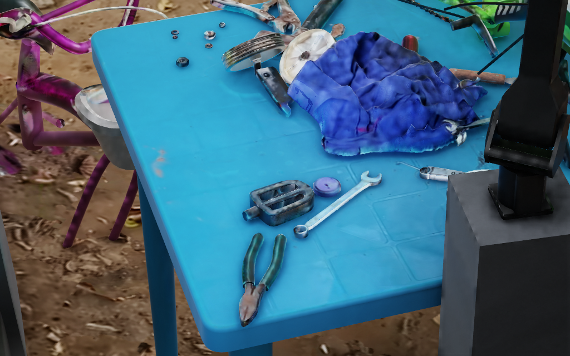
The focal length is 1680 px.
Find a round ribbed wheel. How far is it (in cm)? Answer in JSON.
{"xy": [254, 58], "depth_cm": 255.5}
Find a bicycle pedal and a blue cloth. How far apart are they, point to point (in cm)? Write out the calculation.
Bicycle pedal: pixel (283, 203), depth ≈ 231.2 cm
Blue cloth: pixel (374, 116), depth ≈ 242.6 cm
Gap across the image ≈ 18.0 cm
Depth gap = 242.6 − 231.2 = 11.4 cm
Distance = √(gap across the image² + depth gap²) = √(18.0² + 11.4²) = 21.3 cm
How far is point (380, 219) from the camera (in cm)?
230.6
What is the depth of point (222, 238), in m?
2.278
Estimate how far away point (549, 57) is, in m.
1.916
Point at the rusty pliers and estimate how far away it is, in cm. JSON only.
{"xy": [291, 20], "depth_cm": 269.2}
